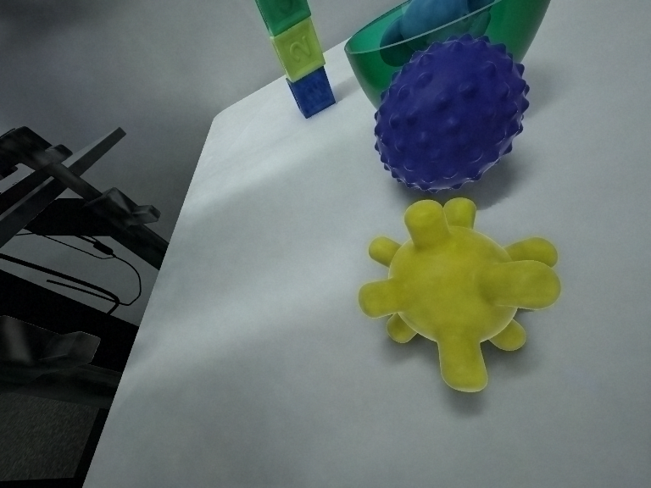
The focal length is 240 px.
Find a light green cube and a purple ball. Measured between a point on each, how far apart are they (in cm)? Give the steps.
Light green cube: pixel (309, 58), depth ≈ 33.1 cm
Purple ball: pixel (480, 83), depth ≈ 11.3 cm
Difference across the image ≈ 20.5 cm
Depth difference = 33.1 − 11.3 = 21.8 cm
Total distance = √(difference across the image² + depth difference²) = √(20.5² + 21.8²) = 29.9 cm
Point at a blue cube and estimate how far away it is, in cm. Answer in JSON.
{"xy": [303, 91], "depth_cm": 35.9}
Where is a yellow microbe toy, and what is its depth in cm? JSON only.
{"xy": [446, 291], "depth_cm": 7.9}
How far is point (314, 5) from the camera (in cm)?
61.7
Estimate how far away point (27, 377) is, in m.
0.164
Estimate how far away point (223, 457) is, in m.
0.119
